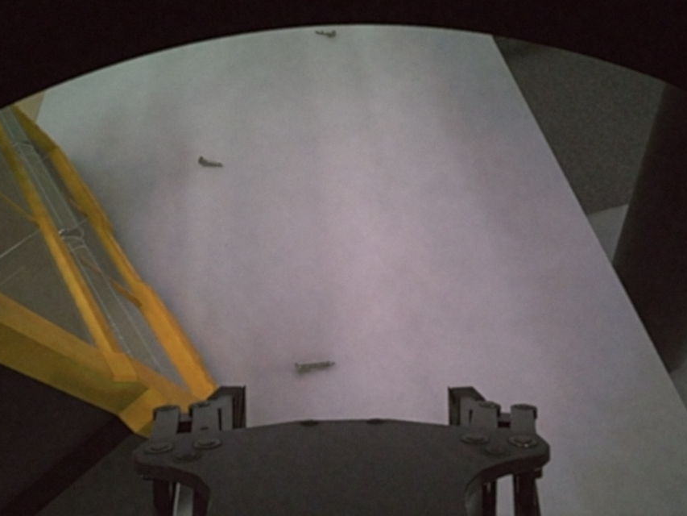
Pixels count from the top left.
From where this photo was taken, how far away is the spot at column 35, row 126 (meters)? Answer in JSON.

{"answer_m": 0.476}

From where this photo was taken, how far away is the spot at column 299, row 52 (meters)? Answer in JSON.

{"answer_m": 0.514}

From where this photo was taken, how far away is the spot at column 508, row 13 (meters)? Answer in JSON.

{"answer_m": 0.017}

